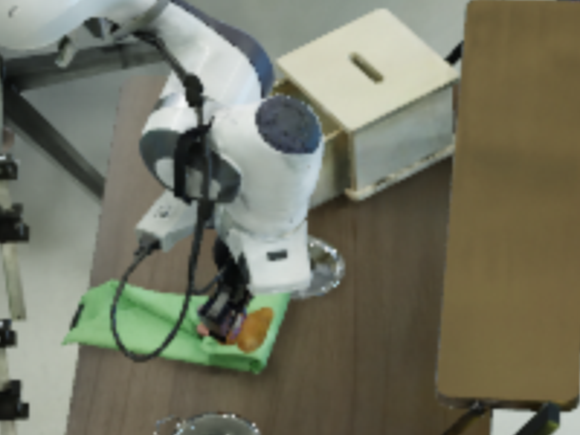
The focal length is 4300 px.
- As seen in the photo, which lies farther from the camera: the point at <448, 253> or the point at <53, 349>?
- The point at <53, 349>
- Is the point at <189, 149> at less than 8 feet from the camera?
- No
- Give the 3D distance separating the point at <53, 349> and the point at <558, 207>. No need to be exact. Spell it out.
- Four feet
